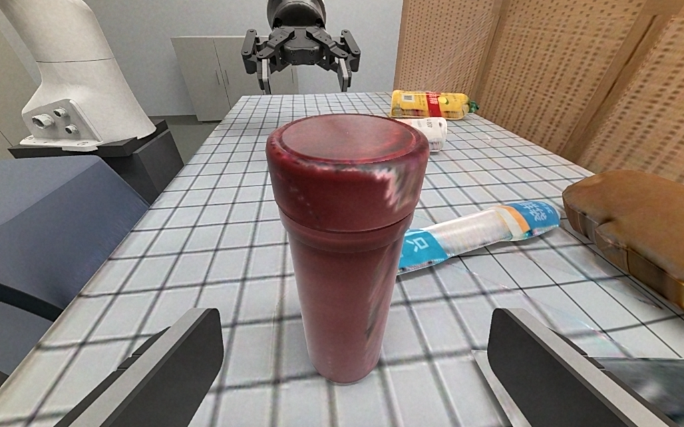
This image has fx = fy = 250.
| closer to camera (the yellow cylindrical container @ <400, 106> vs the surface at <641, 215>) | surface at <641, 215> |
| closer to camera (the surface at <348, 179> vs the surface at <628, 203>) | surface at <348, 179> |
| closer to camera (the surface at <635, 276> vs the surface at <279, 18>) | surface at <635, 276> |
| closer to camera (the surface at <447, 241> vs the surface at <141, 409>) | surface at <141, 409> |
| range the yellow cylindrical container @ <400, 106> to the surface at <447, 241> (cm) | 51.9 |
| true distance the surface at <279, 18> to the surface at <641, 215> (cm) | 46.1 |
| d(the surface at <628, 203>, the surface at <141, 409>) (cm) | 37.3 |
| the surface at <635, 276> to the surface at <348, 179> dist (cm) | 33.2 |
